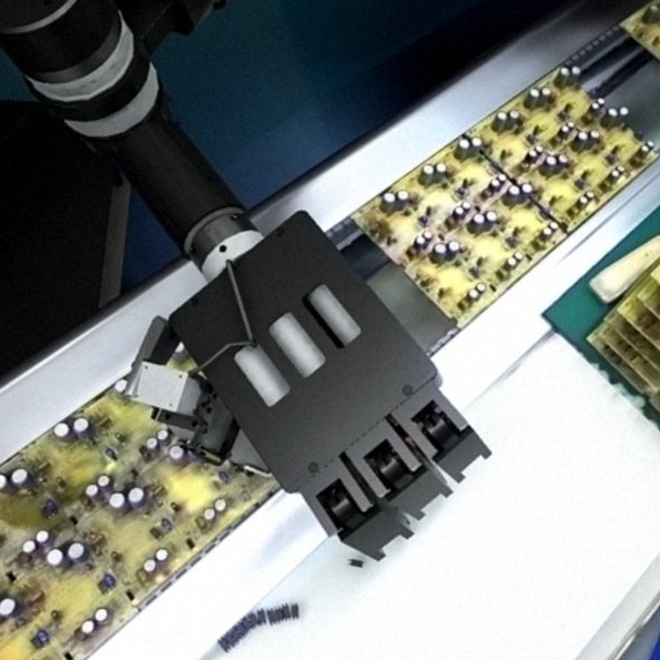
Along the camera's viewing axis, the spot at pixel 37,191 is 1.09 meters out.
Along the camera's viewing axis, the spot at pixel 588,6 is 0.77 meters out.
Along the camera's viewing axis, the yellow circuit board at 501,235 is 0.64 meters out.
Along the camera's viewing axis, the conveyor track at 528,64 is 0.73 meters out.
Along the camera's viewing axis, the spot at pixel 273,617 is 0.49 meters out.
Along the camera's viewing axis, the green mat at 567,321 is 0.61 meters out.
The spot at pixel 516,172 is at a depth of 0.67 meters.
